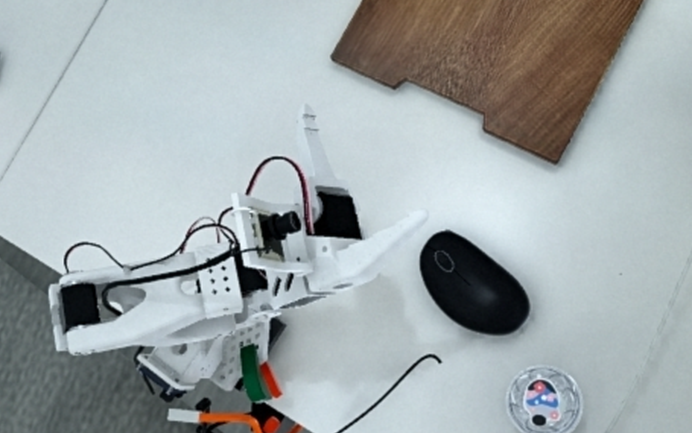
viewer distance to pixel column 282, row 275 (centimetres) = 56.1
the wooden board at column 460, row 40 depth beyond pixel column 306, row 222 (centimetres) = 24.9
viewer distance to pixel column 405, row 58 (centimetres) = 78.6
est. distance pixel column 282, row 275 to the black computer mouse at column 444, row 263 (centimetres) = 20.8
